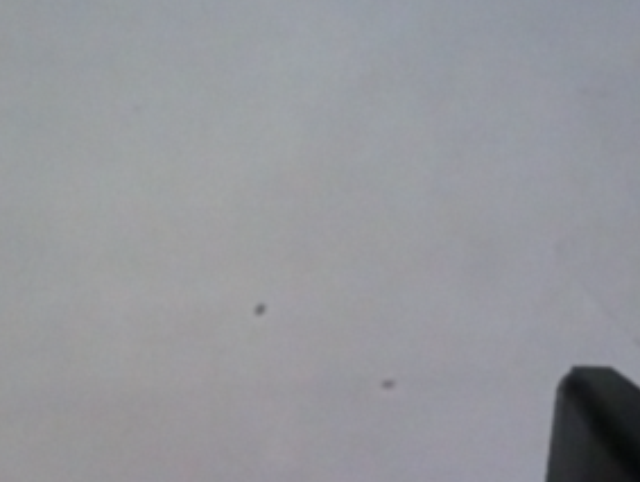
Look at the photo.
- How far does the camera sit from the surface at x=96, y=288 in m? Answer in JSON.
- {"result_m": 0.302}
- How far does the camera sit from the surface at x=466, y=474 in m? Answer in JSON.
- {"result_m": 0.293}
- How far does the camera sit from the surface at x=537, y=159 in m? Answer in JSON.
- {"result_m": 0.305}
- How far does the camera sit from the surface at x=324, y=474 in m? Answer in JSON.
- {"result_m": 0.293}
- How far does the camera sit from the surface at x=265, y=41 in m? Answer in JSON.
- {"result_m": 0.312}
